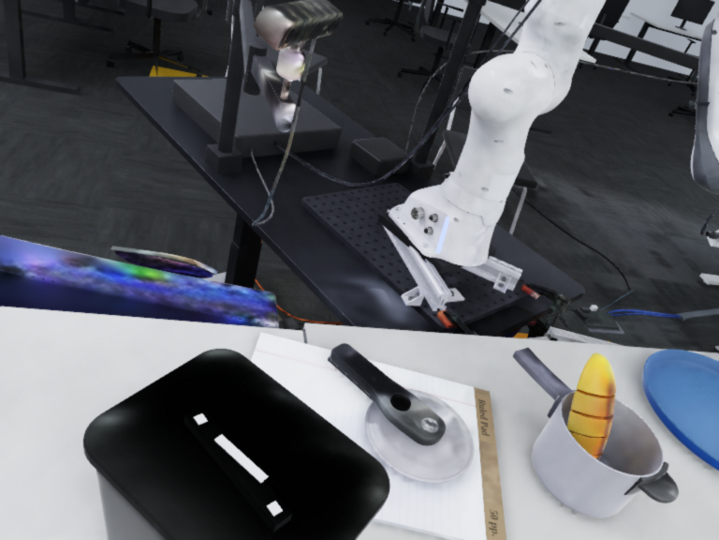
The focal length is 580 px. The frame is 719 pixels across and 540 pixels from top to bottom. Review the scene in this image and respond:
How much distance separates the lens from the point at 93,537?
49.1 centimetres

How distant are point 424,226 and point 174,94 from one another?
806 mm

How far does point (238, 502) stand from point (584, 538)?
42.5 cm

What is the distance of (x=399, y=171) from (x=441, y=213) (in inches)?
17.97

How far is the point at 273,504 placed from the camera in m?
0.368

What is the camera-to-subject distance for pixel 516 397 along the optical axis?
0.769m

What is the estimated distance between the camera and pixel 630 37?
125.9cm

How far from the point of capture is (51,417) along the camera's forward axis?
57.1 centimetres

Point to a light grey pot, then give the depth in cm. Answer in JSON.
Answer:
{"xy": [642, 464], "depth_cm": 65.8}

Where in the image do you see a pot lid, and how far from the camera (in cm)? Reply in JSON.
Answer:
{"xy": [414, 429], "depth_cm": 63.3}

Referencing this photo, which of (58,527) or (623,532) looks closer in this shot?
(58,527)

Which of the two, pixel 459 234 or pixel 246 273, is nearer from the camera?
pixel 459 234

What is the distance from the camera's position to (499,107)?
89.5 centimetres

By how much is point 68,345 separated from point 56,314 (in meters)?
0.054

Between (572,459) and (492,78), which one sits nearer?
(572,459)

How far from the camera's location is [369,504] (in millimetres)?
396

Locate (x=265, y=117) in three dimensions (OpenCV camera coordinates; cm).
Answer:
(-23.6, -38.2, 145.3)

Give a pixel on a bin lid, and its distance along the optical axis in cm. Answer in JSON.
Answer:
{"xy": [268, 473], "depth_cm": 39.4}

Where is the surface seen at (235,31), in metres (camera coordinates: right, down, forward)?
(-0.245, -0.470, 1.140)

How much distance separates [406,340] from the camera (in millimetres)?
803
